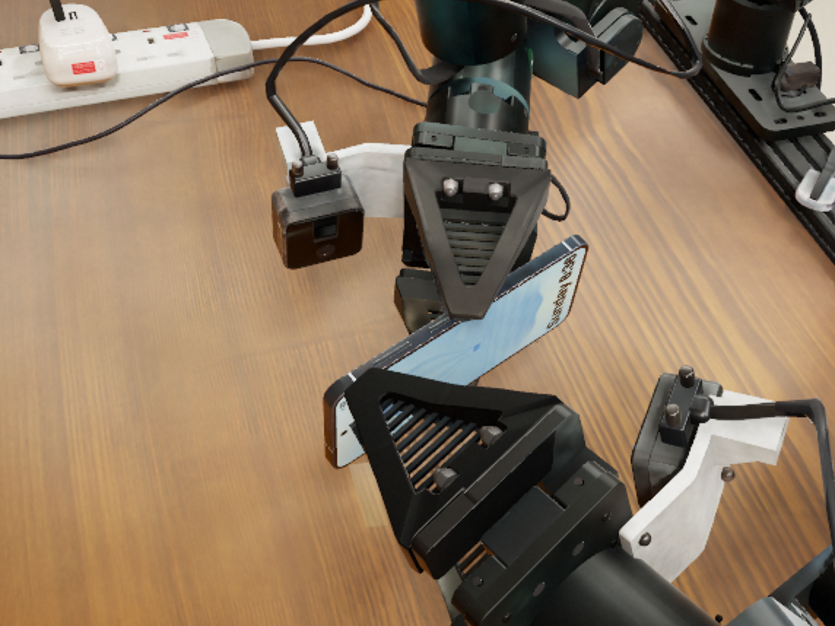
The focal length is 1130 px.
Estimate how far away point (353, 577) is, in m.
0.58
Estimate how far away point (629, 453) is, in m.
0.65
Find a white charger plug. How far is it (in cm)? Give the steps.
Pixel: (78, 37)
Edges: (39, 52), (110, 37)
Apparent span = √((110 - 39)² + (52 - 37)²) = 73 px
Real span ≈ 4.8 cm
Depth = focal length × real span / apparent span = 1130 × 4.8 / 73 = 74.3 cm
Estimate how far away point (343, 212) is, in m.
0.55
